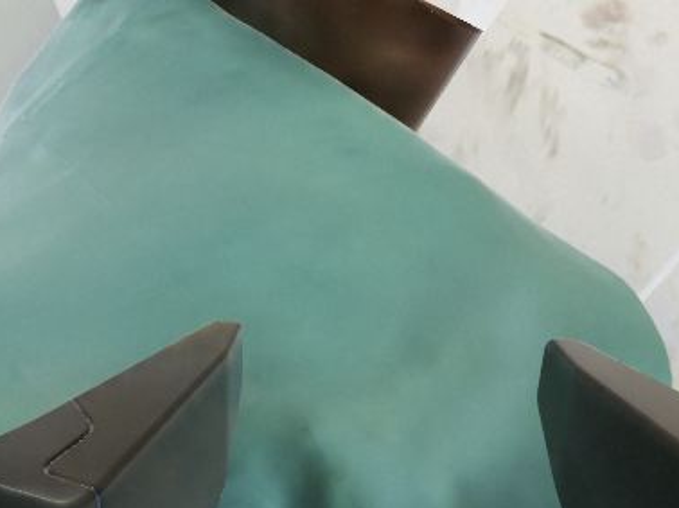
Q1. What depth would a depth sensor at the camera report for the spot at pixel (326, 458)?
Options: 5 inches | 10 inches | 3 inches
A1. 5 inches

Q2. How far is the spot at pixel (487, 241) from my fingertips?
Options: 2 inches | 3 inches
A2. 3 inches

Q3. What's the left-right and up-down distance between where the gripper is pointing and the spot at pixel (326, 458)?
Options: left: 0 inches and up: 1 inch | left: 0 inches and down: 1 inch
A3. left: 0 inches and down: 1 inch

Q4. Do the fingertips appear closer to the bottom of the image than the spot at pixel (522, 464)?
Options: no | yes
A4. no

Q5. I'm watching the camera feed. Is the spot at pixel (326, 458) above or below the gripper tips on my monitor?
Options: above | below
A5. below

